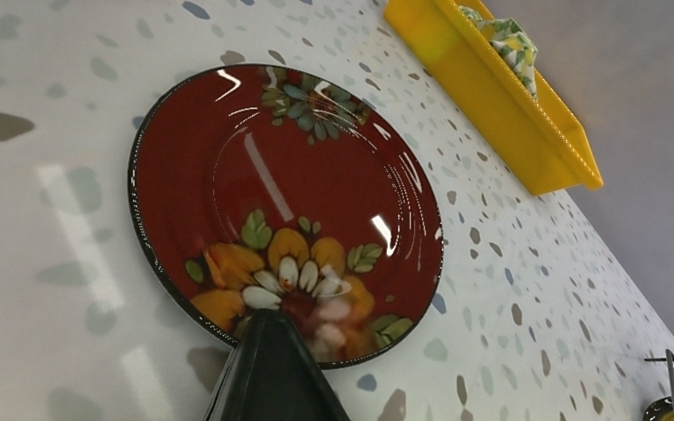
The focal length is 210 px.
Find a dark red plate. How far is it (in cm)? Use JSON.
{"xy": [349, 229], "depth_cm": 12.0}
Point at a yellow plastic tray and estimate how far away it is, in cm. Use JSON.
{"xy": [478, 91], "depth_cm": 27.8}
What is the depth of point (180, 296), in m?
0.06
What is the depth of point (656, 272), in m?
0.39
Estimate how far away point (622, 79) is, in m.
0.34
